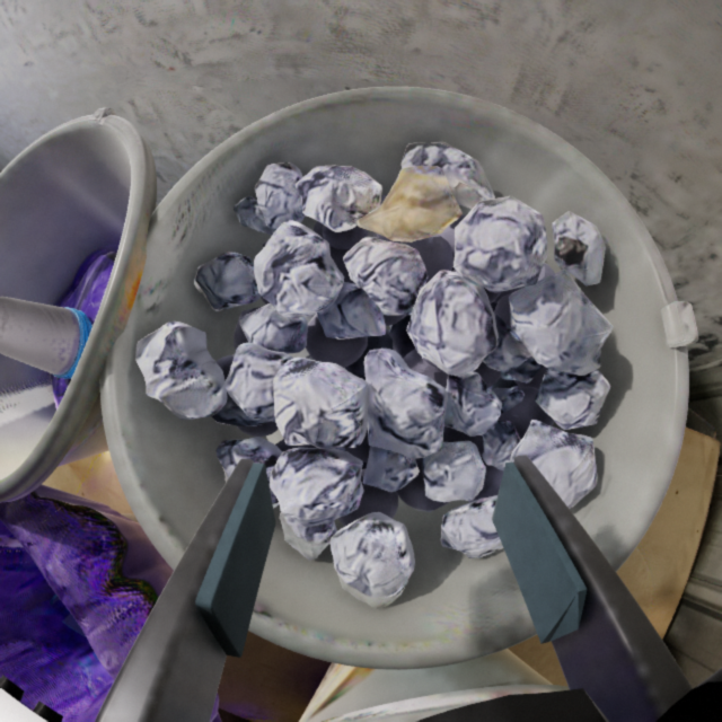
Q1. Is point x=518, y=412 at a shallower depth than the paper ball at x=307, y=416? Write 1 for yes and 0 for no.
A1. 0

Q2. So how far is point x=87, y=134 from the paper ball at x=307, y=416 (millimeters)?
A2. Approximately 303 mm.

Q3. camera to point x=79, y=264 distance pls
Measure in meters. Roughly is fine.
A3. It's about 0.32 m away.

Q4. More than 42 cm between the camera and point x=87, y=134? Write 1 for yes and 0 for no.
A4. 0

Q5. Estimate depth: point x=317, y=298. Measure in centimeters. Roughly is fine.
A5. Close to 17 cm.

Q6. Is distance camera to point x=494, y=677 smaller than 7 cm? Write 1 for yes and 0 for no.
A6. 0

